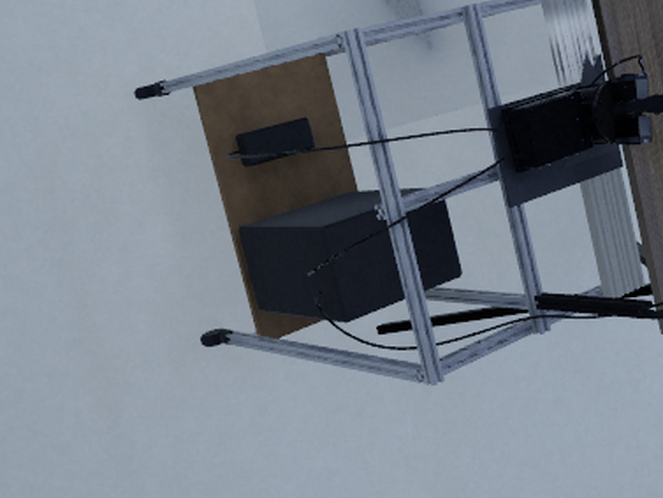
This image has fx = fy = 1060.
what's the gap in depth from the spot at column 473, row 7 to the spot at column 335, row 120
0.52m.
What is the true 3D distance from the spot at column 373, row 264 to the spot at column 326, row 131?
0.40m.
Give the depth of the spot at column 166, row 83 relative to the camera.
1.92m.
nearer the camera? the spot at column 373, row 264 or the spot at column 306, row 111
The spot at column 373, row 264.
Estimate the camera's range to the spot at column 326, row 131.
2.01m.
